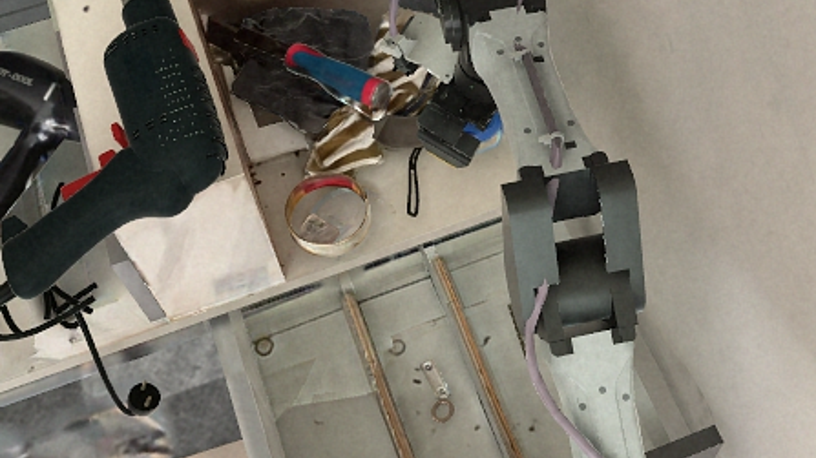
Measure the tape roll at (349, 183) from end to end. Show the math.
True size ≈ 9.0 cm
Endpoints: (284, 214), (370, 214)
Apparent size = 370 - 284 = 86 px
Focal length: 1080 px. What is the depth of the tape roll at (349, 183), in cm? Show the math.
Depth = focal length * true size / apparent size = 1080 * 9.0 / 86 = 113.0 cm
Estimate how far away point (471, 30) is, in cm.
85.7
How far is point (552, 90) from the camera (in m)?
0.801
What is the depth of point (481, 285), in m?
1.280
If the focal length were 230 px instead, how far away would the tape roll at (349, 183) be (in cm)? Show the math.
Depth = focal length * true size / apparent size = 230 * 9.0 / 86 = 24.1 cm
